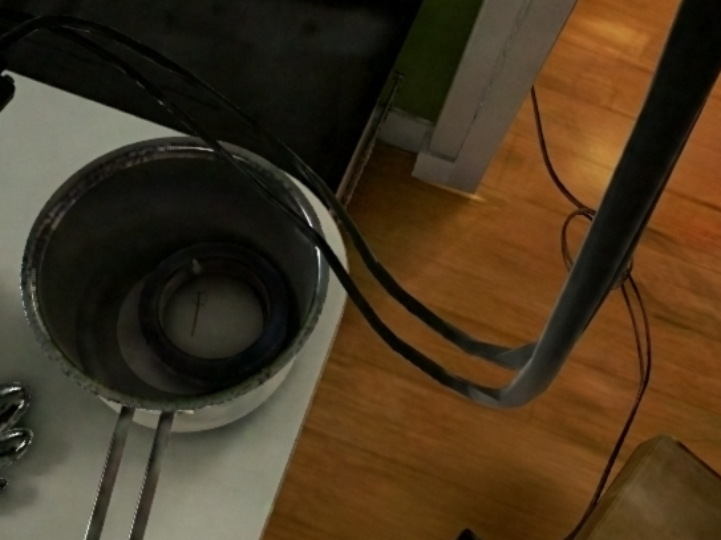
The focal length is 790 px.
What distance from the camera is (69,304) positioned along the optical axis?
51.7 centimetres

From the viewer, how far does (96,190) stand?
48.8cm

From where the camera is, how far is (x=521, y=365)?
153 millimetres

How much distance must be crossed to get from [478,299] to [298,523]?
476 millimetres

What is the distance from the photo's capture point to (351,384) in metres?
1.284

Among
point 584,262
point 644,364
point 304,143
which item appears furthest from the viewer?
point 644,364

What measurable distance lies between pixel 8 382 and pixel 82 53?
48.1 centimetres

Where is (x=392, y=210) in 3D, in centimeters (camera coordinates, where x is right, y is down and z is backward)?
(5.7, -10.7, -141.7)

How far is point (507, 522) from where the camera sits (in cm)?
122.8

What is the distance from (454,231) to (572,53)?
1.641 ft

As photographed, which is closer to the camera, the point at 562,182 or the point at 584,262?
the point at 584,262

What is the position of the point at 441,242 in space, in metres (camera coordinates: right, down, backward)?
(0.144, -0.050, -1.404)

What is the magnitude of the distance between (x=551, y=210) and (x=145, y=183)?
3.495 ft

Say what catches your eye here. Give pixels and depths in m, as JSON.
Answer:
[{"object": "silver measuring spoons", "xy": [1, 451], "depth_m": 0.502}]

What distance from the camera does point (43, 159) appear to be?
0.590 metres

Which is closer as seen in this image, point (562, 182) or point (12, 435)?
point (12, 435)

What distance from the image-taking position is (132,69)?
0.364m

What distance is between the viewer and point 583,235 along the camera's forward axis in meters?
1.443
